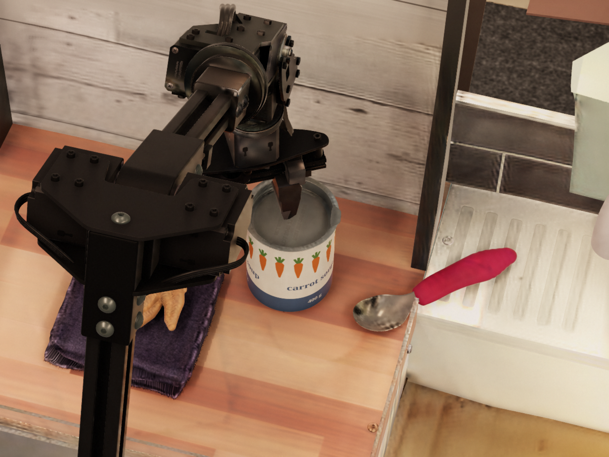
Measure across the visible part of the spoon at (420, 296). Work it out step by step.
Physical span ≈ 12.8 cm
Opposite edges: (357, 323), (517, 255)
Apparent span = √((517 − 357)² + (323 − 255)²) = 174 px
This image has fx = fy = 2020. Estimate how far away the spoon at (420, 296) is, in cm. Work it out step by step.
Depth = focal length × physical span ÷ apparent span = 2020 × 12.8 ÷ 174 = 148.6 cm
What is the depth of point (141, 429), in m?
1.371
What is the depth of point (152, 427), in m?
1.372
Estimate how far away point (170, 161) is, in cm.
100.9
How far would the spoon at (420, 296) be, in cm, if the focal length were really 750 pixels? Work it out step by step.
Depth = focal length × physical span ÷ apparent span = 750 × 12.8 ÷ 174 = 55.2 cm
